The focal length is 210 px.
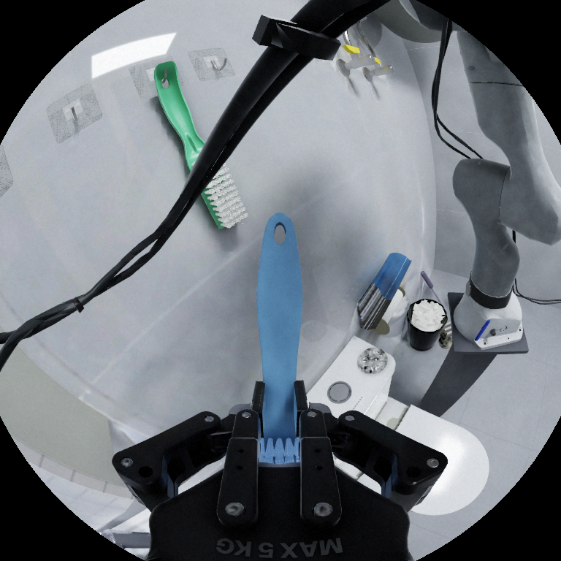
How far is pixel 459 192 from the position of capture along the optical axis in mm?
279

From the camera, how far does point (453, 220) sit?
1219 millimetres

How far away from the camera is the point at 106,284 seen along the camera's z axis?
9.2cm

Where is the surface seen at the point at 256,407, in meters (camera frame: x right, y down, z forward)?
(-0.013, 0.070, 0.104)

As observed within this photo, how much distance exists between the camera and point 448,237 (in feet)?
4.358

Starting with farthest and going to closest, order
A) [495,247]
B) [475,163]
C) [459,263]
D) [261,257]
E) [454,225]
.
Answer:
[459,263] → [454,225] → [495,247] → [475,163] → [261,257]

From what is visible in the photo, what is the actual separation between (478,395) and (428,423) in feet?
2.165

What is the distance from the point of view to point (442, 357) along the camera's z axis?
1.041 meters

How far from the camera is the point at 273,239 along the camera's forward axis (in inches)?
4.99

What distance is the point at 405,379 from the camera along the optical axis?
1.059 metres

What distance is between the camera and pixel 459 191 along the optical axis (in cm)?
27.8

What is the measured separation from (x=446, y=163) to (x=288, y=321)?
165.0 centimetres

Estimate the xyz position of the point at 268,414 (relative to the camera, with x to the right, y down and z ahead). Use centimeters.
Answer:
(-0.8, 9.2, 12.8)

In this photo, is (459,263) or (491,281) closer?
(491,281)

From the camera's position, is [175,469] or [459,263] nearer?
[175,469]

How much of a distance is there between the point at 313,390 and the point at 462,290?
1624 millimetres

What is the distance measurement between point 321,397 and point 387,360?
0.666 ft
